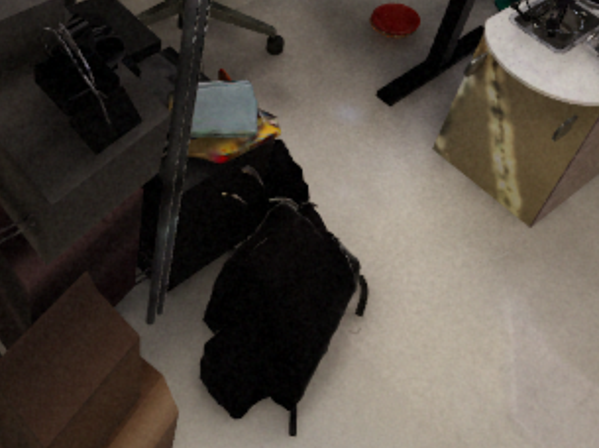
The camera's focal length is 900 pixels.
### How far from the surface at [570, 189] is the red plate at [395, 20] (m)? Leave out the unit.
0.91

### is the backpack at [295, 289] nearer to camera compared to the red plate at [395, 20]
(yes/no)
yes

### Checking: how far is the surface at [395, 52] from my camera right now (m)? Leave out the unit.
3.28

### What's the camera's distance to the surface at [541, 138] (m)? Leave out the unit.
2.67

